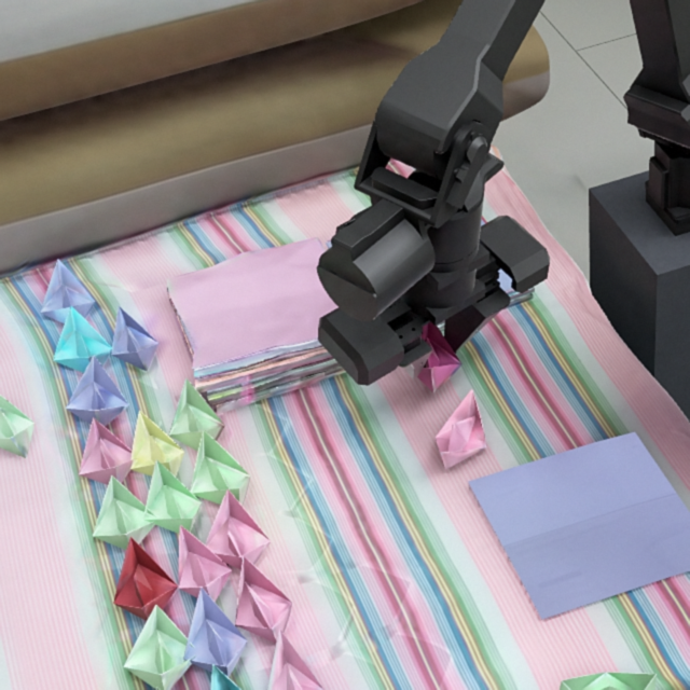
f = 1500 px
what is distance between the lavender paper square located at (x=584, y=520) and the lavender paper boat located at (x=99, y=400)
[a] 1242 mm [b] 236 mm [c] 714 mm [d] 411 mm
d
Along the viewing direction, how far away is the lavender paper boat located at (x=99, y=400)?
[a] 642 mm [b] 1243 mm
b
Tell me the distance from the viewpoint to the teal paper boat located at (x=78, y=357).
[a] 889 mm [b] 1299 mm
b
